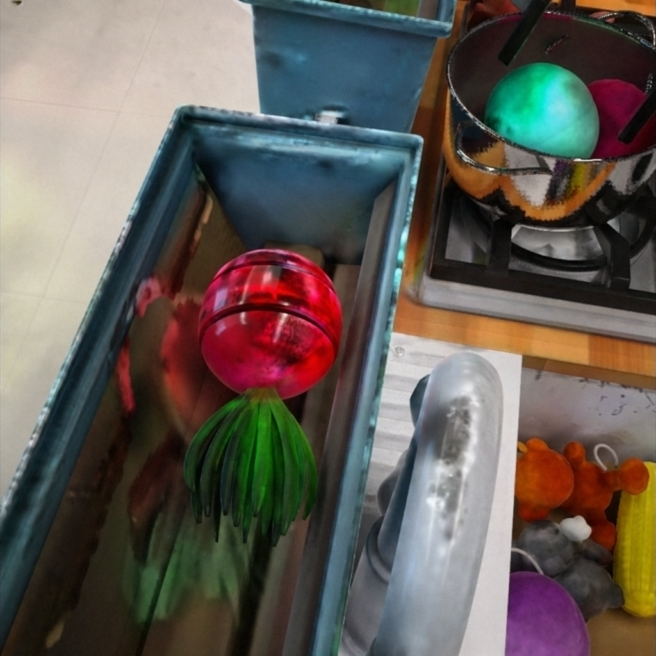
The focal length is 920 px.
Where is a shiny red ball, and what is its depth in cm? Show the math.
Location: (279, 329)
Opposite edges: (249, 528), (278, 249)
Size in the image = √((278 − 249)² + (528 − 249)²) = 281 px
Actual size ≈ 9.3 cm
Distance from the camera = focal length × actual size / size in the image = 920 × 9.3 / 281 = 30.4 cm
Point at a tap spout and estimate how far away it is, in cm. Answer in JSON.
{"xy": [435, 574], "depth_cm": 20.3}
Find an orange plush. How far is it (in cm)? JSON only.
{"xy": [556, 477], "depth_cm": 51.7}
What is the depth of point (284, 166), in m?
0.371
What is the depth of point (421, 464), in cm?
21.5
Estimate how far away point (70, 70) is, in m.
1.563
